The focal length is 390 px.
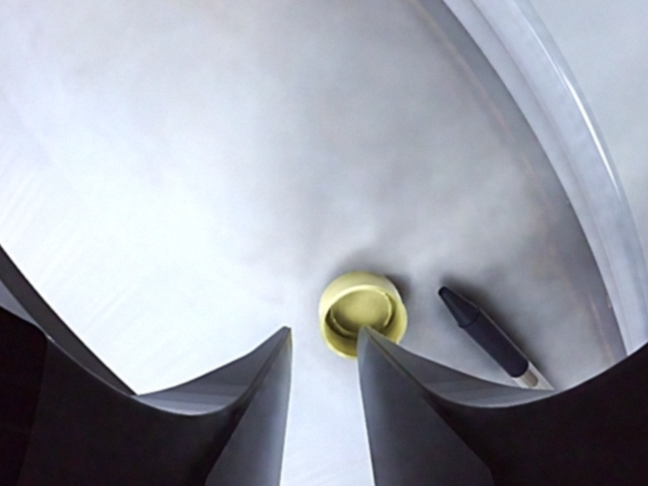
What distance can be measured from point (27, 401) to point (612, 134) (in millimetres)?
117

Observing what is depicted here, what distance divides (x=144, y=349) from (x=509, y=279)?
155 millimetres

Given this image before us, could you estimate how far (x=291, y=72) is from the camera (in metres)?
0.117

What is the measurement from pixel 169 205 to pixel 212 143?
1.08 inches

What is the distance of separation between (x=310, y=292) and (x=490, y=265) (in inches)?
2.77

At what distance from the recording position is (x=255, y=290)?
0.142 meters

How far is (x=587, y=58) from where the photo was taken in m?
0.067

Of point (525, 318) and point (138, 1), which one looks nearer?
point (138, 1)

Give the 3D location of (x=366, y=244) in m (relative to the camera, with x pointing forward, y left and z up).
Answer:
(0.137, -0.015, -0.001)

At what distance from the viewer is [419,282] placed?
14.2 cm

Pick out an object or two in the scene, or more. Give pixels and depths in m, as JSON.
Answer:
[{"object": "pen", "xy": [509, 362], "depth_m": 0.144}]

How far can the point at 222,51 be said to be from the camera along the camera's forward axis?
0.114 m

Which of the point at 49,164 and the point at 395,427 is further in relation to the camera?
the point at 49,164

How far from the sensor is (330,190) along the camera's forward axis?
130 millimetres

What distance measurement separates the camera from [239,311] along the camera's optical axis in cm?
14.4

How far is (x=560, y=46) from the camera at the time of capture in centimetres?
6.7

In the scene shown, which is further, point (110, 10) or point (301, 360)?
point (301, 360)

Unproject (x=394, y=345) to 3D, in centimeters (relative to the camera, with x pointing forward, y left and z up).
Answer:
(8.9, -1.7, -2.4)
